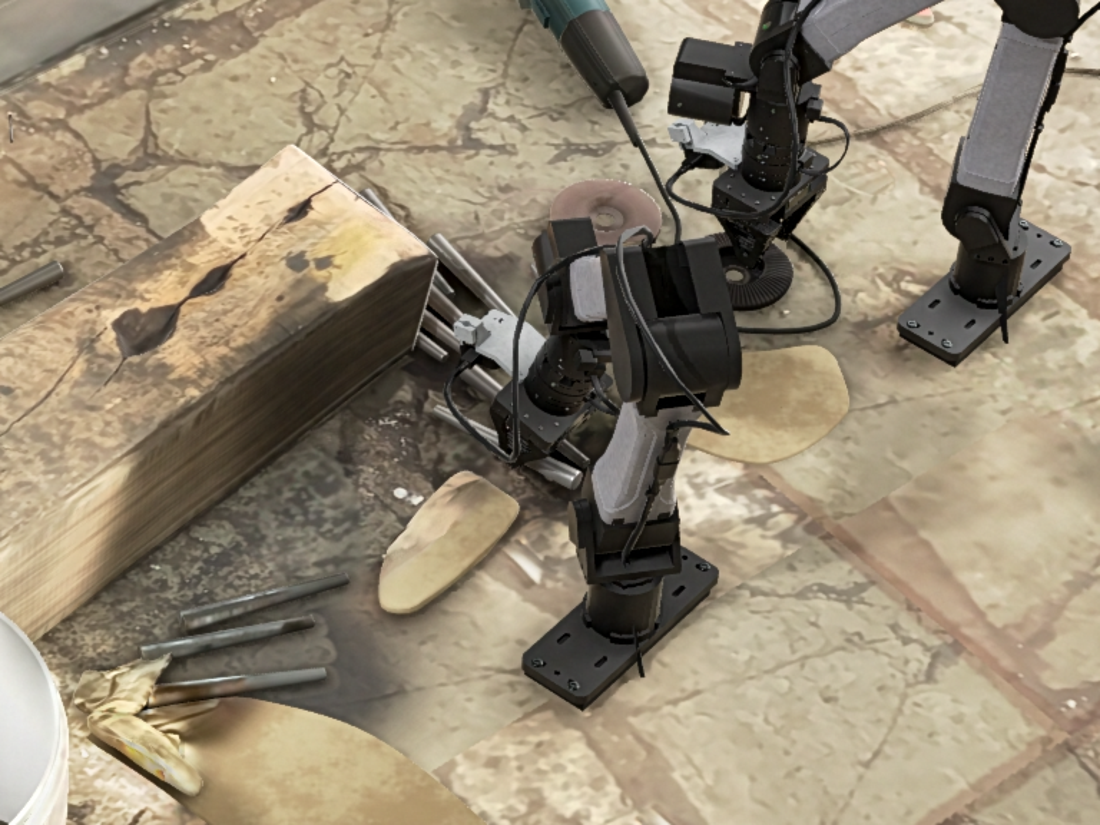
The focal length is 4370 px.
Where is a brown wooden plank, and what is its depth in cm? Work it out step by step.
Position in the image: (135, 347)
Edge pixels: (99, 278), (250, 475)
Span in pixels = sqrt((250 - 99)**2 + (475 - 278)**2) = 248 px
True span ~ 21.7 cm
Depth = focal length * true span / span in pixels = 4370 * 21.7 / 248 = 382.4 cm
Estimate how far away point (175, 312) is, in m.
3.79
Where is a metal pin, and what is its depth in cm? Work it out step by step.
Position in the image: (239, 605)
Edge pixels: (179, 622), (349, 582)
Span in pixels = sqrt((349 - 179)**2 + (622 - 582)**2) = 175 px
True span ~ 15.6 cm
Depth = focal length * true span / span in pixels = 4370 * 15.6 / 175 = 389.6 cm
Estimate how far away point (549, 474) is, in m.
3.86
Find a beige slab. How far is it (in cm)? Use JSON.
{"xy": [436, 553], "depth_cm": 376.7}
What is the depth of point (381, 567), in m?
3.76
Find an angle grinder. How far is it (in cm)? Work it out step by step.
Position in the image: (625, 86)
Edge pixels: (577, 73), (624, 34)
Span in pixels = sqrt((624 - 577)**2 + (73 - 34)**2) = 61 px
True span ~ 5.9 cm
Depth = focal length * true span / span in pixels = 4370 * 5.9 / 61 = 422.7 cm
